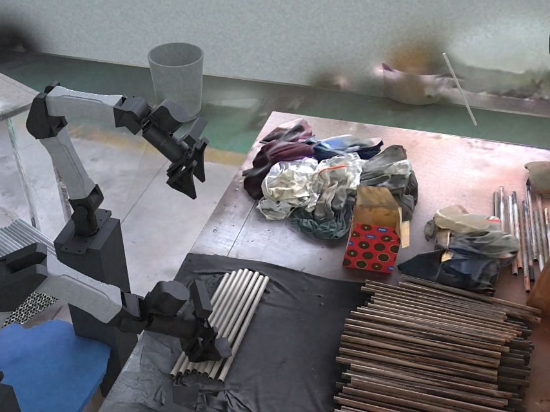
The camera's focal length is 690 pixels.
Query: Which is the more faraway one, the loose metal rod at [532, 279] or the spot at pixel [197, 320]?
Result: The loose metal rod at [532, 279], it's more distant.
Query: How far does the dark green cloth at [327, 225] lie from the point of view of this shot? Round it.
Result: 6 feet or so.
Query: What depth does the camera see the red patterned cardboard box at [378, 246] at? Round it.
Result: It's roughly 6 feet from the lens.
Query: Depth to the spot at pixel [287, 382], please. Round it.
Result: Somewhere near 5 feet.
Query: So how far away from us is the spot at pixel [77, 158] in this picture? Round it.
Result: Estimated at 6 feet.
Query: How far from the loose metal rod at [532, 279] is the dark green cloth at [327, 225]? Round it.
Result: ~2 feet
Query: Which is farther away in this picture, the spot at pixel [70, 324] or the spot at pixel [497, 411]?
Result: The spot at pixel [70, 324] is further away.
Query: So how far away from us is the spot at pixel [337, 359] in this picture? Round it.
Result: Estimated at 5 feet.
